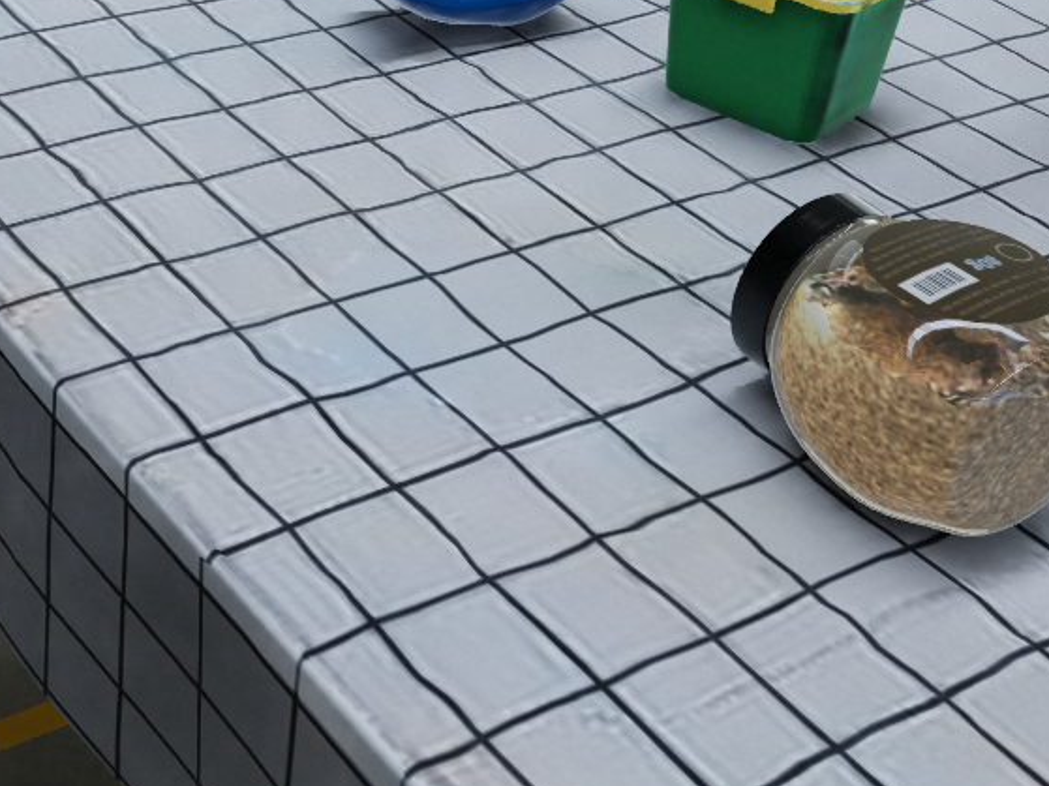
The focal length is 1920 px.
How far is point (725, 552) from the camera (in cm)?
54.4
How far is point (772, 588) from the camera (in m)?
0.532
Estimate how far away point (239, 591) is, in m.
0.520
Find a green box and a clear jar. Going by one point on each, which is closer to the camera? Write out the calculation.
Green box: pixel (798, 100), depth ≈ 74.8 cm
Clear jar: pixel (946, 434), depth ≈ 52.0 cm
Compare the depths: 52.0 < 74.8
Answer: clear jar
